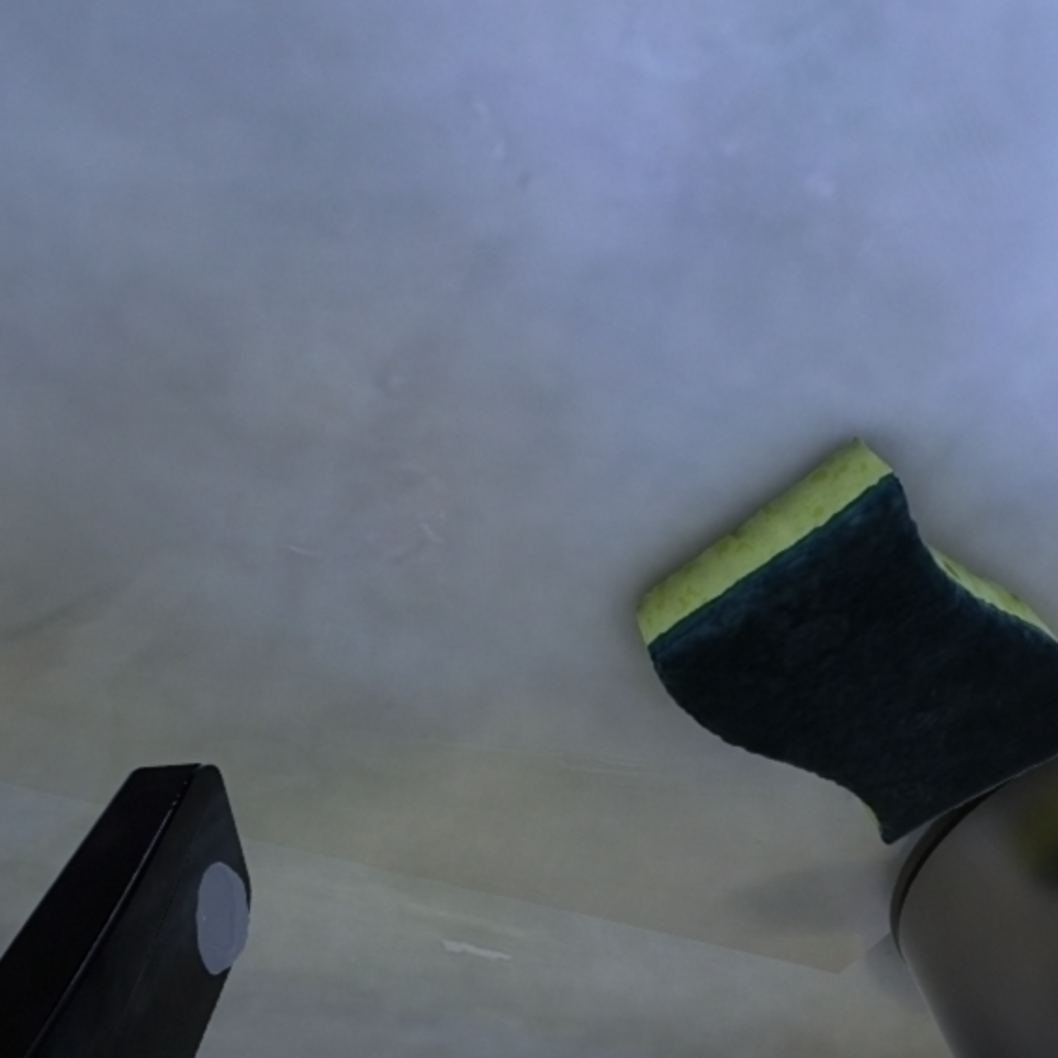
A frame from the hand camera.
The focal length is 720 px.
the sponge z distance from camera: 15.8 cm.
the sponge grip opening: 6.7 cm.
